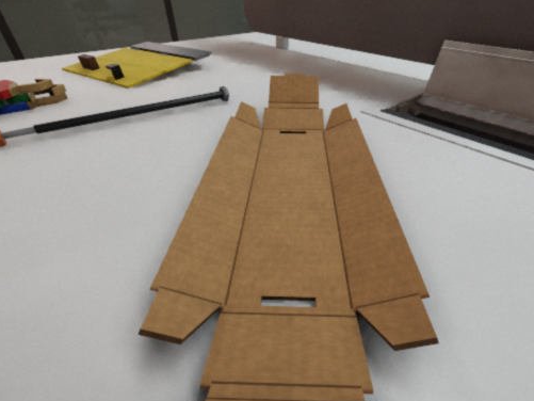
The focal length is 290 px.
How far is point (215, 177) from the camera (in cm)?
17.2
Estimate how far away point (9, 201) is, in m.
0.176
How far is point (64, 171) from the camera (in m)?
0.203
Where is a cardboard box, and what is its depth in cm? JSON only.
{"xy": [282, 394], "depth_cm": 8.6}
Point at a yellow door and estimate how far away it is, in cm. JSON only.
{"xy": [123, 68], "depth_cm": 39.3}
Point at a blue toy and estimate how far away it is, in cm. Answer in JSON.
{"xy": [29, 103], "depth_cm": 29.1}
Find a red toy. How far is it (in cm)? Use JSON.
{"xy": [12, 86], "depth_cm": 28.1}
